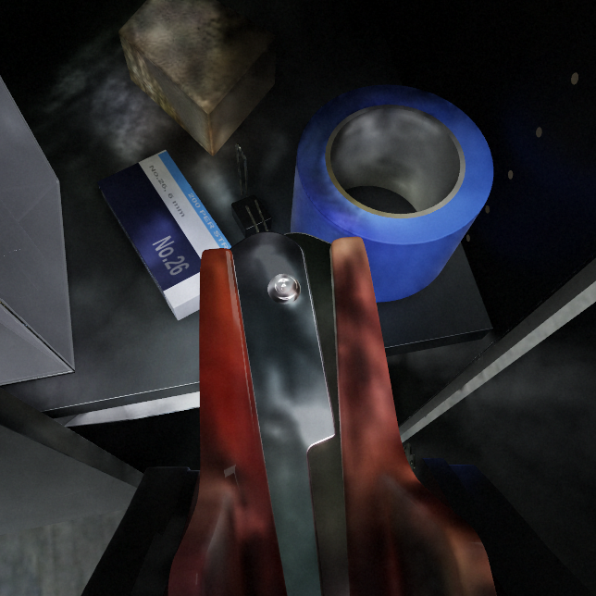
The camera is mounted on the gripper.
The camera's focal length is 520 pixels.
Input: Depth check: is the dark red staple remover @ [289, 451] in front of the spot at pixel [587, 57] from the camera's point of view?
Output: yes
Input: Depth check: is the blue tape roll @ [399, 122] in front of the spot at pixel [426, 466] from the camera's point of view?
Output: no
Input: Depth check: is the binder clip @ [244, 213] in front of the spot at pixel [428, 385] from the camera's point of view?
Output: yes
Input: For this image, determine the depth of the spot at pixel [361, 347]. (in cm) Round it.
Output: 6 cm
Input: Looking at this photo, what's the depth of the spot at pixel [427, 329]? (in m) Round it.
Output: 0.35 m
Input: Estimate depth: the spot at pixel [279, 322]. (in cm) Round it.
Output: 6 cm
